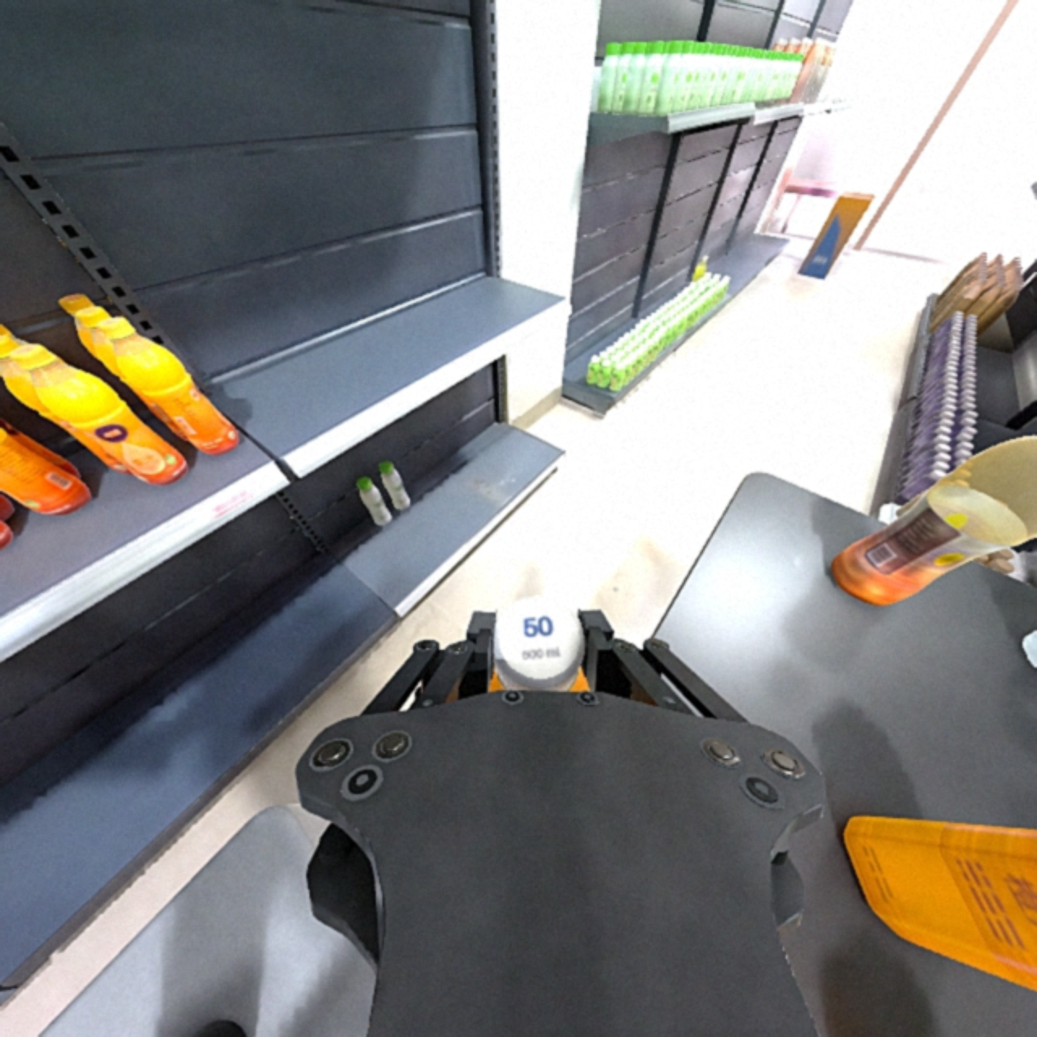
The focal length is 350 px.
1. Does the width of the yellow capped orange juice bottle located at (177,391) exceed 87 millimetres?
No
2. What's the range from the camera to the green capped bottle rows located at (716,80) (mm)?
1169 millimetres.
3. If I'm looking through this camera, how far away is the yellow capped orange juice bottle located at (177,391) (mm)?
507 millimetres or so.
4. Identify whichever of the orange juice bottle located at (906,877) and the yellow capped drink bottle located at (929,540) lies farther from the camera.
The yellow capped drink bottle is farther.
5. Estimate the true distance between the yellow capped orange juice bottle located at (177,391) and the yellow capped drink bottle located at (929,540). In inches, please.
Looks like 35.8 inches.
